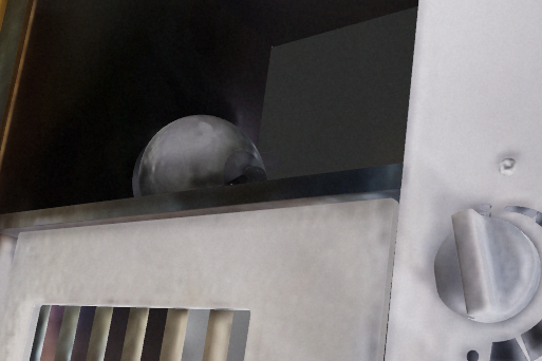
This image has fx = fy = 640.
What width must the gripper clear to close on the hob knob at (468, 261)?
Options: 0.039 metres | 0.058 metres | 0.026 metres | 0.086 metres
0.039 metres
What's the camera's distance to the hob knob at (468, 261)?
Options: 0.149 metres | 0.225 metres | 0.098 metres
0.225 metres
